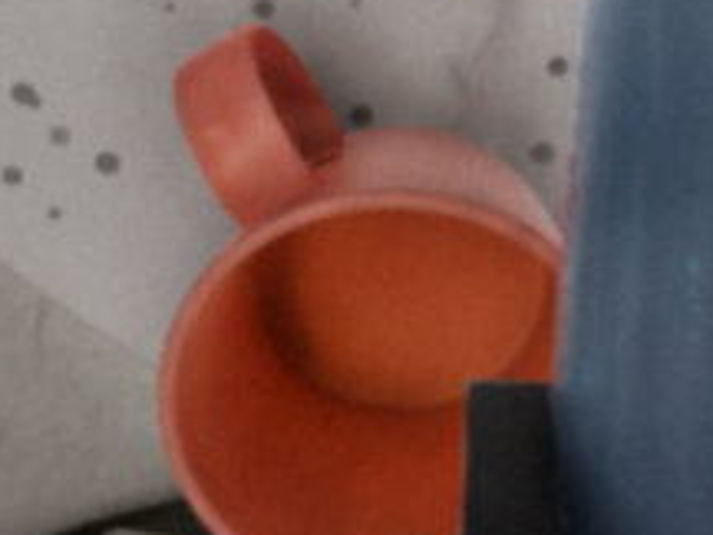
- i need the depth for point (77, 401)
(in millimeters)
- approx. 942mm
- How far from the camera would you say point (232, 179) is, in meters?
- approx. 0.237m
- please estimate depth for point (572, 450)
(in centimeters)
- approx. 14.8cm
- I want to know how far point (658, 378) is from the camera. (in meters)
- approx. 0.141m
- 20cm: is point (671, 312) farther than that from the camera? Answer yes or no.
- no
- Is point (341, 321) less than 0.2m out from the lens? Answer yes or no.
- no
